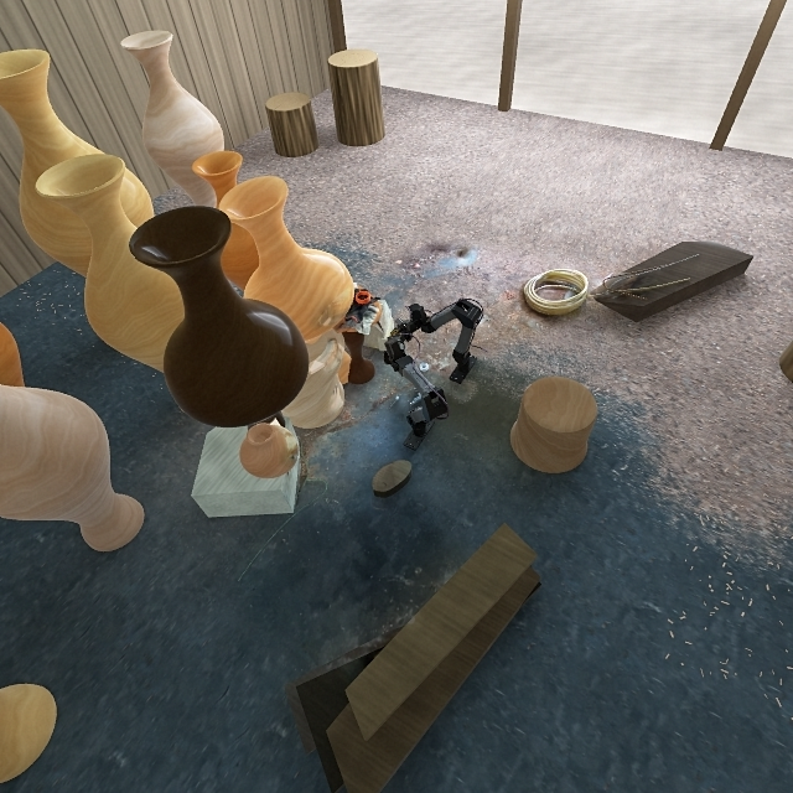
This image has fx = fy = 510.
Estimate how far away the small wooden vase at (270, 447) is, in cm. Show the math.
Physical size ~ 22.4 cm
Endpoints: (256, 476), (282, 426)
Apparent size = sqrt((282 - 256)**2 + (476 - 426)**2) = 56 px
Distance from the camera = focal length * physical size / apparent size = 510 * 22.4 / 56 = 204.0 cm
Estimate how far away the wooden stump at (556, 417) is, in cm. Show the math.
Physical size ~ 42.4 cm
Endpoints: (539, 470), (569, 379)
Apparent size = sqrt((569 - 539)**2 + (470 - 379)**2) = 96 px
Distance from the camera = focal length * physical size / apparent size = 510 * 42.4 / 96 = 225.2 cm
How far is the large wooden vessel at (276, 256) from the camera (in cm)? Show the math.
Physical size ~ 65.2 cm
Endpoints: (230, 191), (329, 330)
Apparent size = sqrt((329 - 230)**2 + (330 - 191)**2) = 171 px
Distance from the camera = focal length * physical size / apparent size = 510 * 65.2 / 171 = 194.5 cm
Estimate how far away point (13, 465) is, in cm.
157.3
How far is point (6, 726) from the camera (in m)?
1.62
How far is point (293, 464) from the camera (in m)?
2.08
